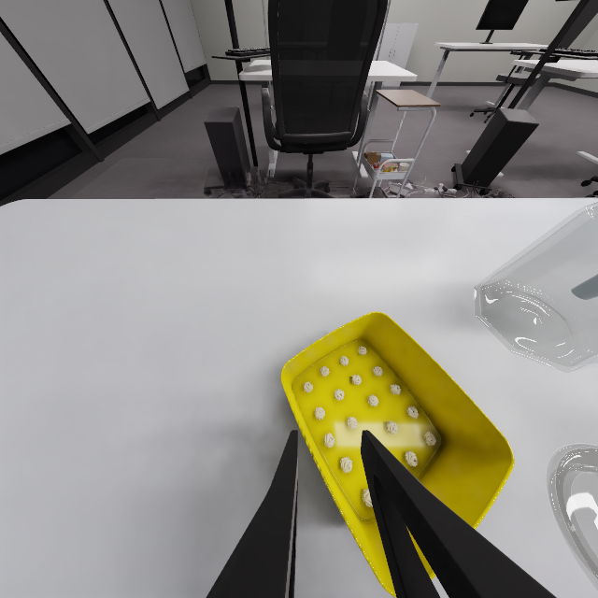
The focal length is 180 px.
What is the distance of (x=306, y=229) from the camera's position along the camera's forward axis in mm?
309

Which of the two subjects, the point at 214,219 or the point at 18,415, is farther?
the point at 214,219

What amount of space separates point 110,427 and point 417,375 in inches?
10.66

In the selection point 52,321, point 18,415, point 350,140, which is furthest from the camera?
point 350,140

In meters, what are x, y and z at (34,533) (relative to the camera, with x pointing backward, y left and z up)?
(-0.125, 0.183, -0.162)

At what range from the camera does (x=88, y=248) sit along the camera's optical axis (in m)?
0.281

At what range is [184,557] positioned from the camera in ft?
0.392

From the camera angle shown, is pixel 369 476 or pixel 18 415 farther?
pixel 18 415

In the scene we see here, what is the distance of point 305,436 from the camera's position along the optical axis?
11.1 centimetres

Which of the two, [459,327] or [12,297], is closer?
[459,327]

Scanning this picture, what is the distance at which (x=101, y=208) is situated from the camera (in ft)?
1.115

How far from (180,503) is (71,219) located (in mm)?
473

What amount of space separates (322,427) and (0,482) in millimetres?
252

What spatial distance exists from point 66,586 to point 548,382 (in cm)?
40.9

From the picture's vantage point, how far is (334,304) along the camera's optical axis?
0.745 ft

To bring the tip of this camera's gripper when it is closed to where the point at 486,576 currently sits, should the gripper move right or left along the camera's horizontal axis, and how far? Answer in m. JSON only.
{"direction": "right", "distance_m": 0.021}

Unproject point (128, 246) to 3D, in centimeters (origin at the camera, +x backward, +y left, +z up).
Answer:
(-28.4, 26.8, 8.3)

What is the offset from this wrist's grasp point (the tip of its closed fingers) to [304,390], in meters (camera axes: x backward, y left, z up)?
(-0.081, 0.010, -0.017)

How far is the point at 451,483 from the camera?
0.119 m

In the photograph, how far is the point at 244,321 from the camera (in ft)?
0.700

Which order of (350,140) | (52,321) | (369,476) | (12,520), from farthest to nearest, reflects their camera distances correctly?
1. (350,140)
2. (52,321)
3. (12,520)
4. (369,476)

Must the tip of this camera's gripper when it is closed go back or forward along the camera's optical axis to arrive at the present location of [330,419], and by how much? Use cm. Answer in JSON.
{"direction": "forward", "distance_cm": 7.2}

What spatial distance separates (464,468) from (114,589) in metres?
0.237

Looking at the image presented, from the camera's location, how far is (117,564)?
0.386 feet

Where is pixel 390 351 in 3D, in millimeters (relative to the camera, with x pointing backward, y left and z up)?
(-174, -88, -51)

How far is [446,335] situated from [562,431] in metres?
0.108

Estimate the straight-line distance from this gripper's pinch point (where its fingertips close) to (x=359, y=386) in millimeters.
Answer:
98
